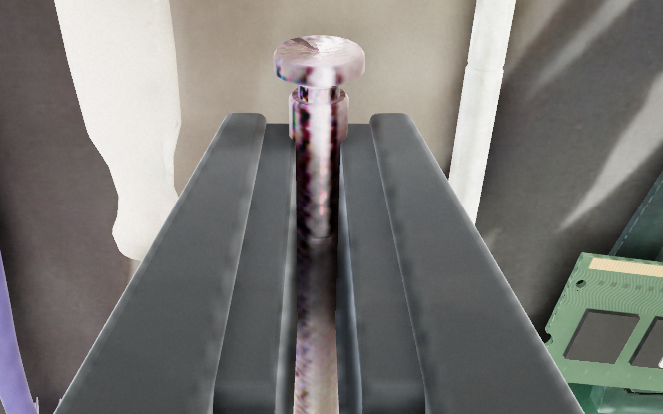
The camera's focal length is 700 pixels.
- How far is point (484, 223) from me, looking through this camera? (in cm) Digits only.
= 12.9
- How far is the green memory module at (644, 315) from me, looking through this camera? (in cm) Digits only.
= 13.1
- How far is point (303, 401) from me, looking through this camera? (in cm) Digits only.
= 8.3
- How far is point (570, 281) from me, looking through this camera? (in cm) Digits only.
= 12.6
